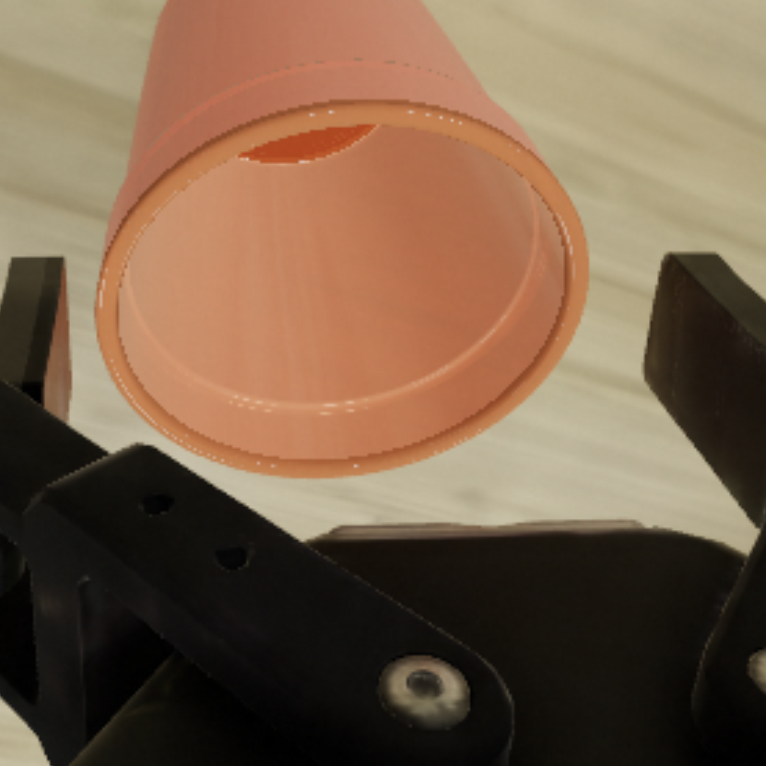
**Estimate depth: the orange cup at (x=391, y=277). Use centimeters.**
21.7 centimeters

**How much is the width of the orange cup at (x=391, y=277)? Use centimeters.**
7.1 centimeters

